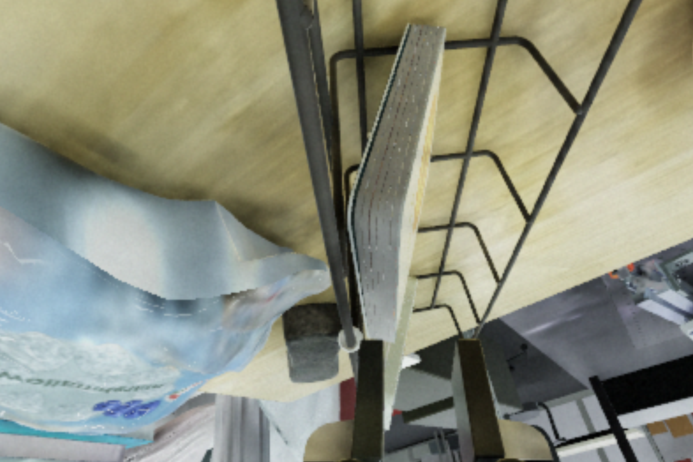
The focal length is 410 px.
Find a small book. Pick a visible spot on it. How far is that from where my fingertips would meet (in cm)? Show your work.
Where the fingertips would meet: pixel (418, 362), depth ~ 13.1 cm
Small book: pixel (390, 249), depth ~ 11.7 cm
Forward = object depth - fingertip depth = 11.7 - 13.1 = -1.4 cm
Right of the fingertips ~ -0.9 cm
Down from the fingertips ~ -3.6 cm
Distance = sqrt(forward**2 + right**2 + down**2) = sqrt((-1.4)**2 + (-0.9)**2 + (-3.6)**2) = 4.0 cm
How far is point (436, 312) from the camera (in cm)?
41.7
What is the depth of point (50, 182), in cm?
16.9
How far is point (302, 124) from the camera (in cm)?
6.7
